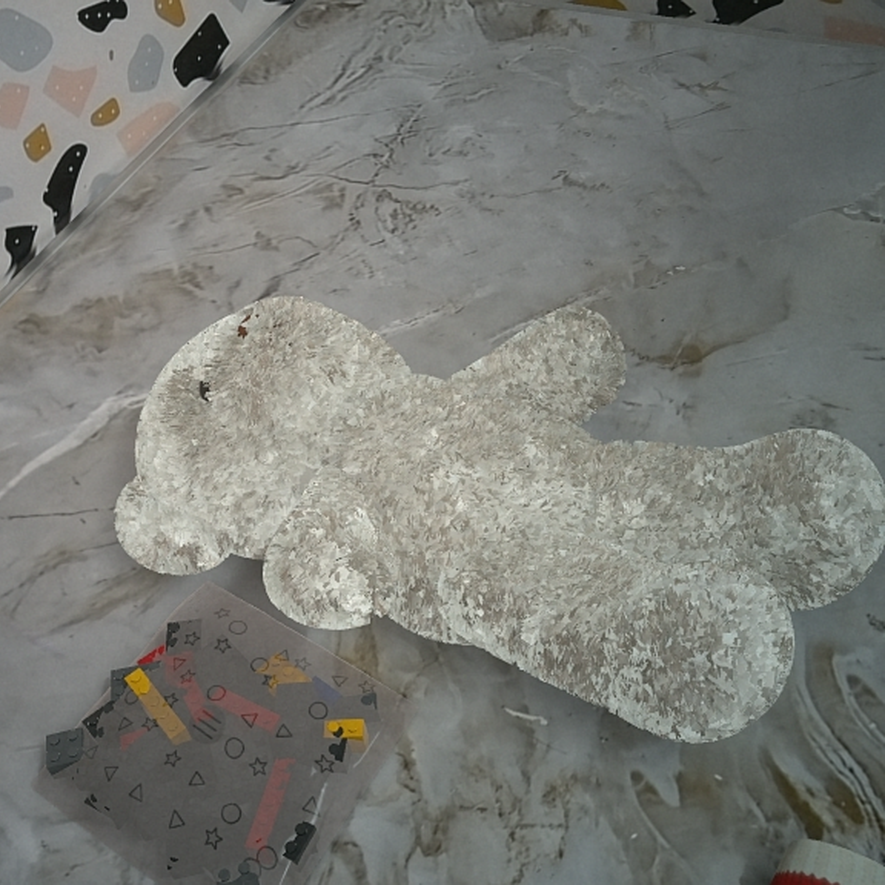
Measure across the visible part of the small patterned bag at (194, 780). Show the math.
Physical size ≈ 12.0 cm
Endpoints: (137, 868), (293, 630)
Apparent size = √((293 - 137)² + (868 - 630)²) = 285 px
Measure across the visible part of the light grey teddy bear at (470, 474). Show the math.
Physical size ≈ 30.2 cm
Endpoints: (158, 375), (845, 593)
Apparent size = √((845 - 158)² + (593 - 375)²) = 721 px
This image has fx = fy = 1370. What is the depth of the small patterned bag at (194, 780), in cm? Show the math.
Distance from the camera = focal length × physical size / apparent size = 1370 × 12.0 / 285 = 57.7 cm
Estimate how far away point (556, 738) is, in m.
0.548
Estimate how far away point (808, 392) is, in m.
0.642
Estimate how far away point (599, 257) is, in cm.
73.7
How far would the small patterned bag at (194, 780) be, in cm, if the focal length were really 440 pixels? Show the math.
Distance from the camera = focal length × physical size / apparent size = 440 × 12.0 / 285 = 18.5 cm
